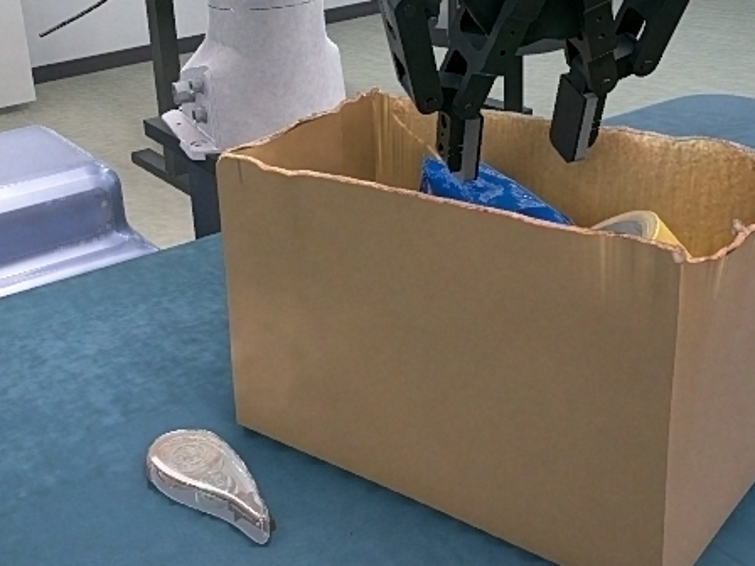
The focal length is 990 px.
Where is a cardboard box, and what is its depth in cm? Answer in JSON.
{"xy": [658, 418], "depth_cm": 36.6}
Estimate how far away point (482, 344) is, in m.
0.412
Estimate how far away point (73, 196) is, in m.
0.887
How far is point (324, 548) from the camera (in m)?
0.446
